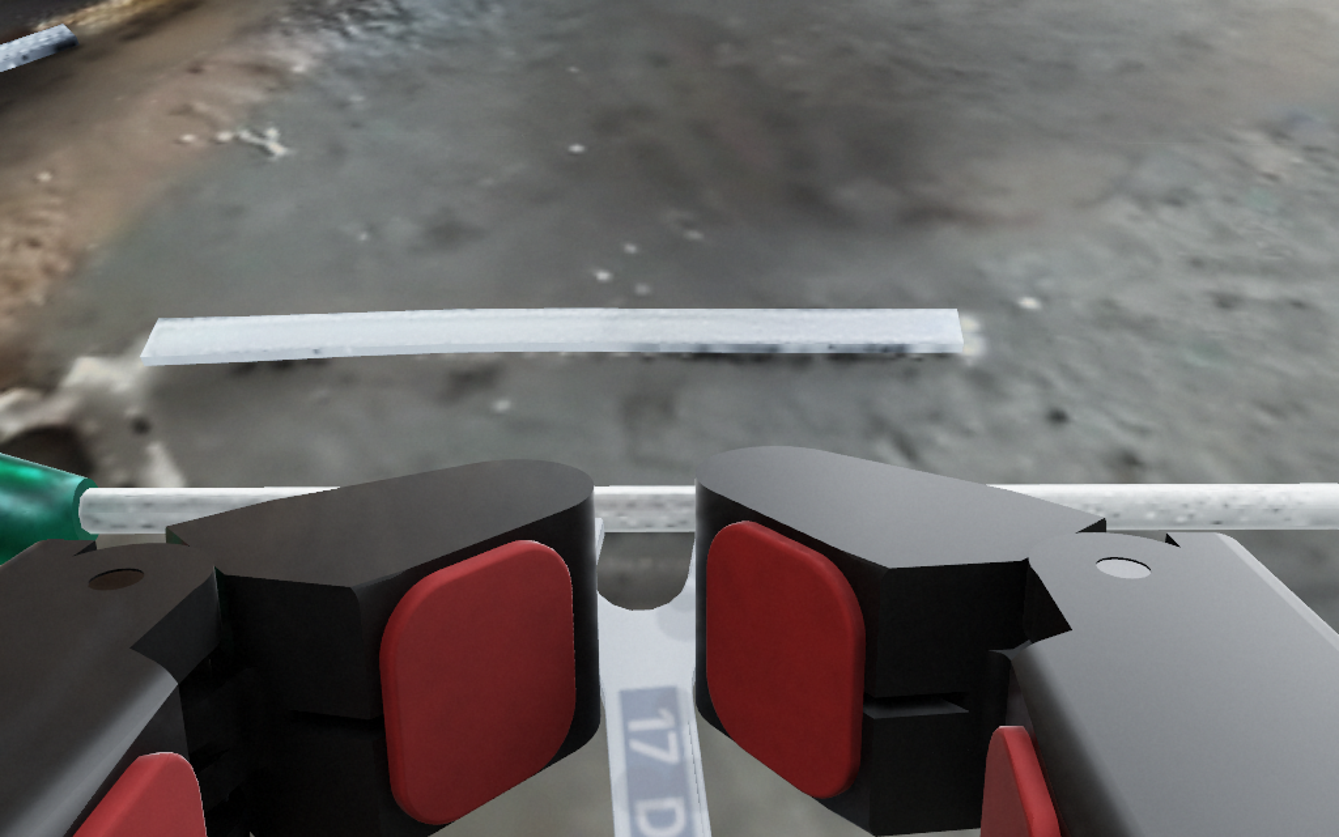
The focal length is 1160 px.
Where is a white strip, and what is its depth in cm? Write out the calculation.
Position in the image: (908, 335)
Opposite edges: (149, 339), (959, 326)
Size in the image = √((959 − 149)² + (339 − 326)²) = 810 px
True size ≈ 20.1 cm
Depth = focal length × true size ÷ size in the image = 1160 × 20.1 ÷ 810 = 28.8 cm
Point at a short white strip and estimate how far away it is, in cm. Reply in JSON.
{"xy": [25, 54], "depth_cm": 38.3}
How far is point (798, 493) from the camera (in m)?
0.163
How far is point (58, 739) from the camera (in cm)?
10.2
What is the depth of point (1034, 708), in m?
0.107
